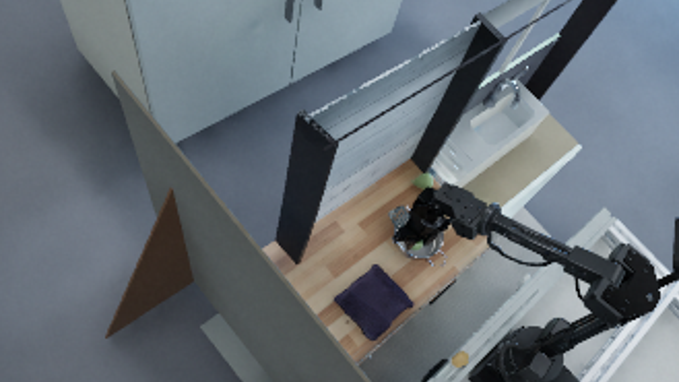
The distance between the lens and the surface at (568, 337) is 31.2 inches.
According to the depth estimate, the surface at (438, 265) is 41.3 inches from the camera.
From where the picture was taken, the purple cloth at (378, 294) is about 39.0 inches away.
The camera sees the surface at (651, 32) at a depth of 90.1 inches.
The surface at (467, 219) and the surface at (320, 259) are 13.9 inches apart.
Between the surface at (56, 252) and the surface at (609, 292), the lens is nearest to the surface at (609, 292).
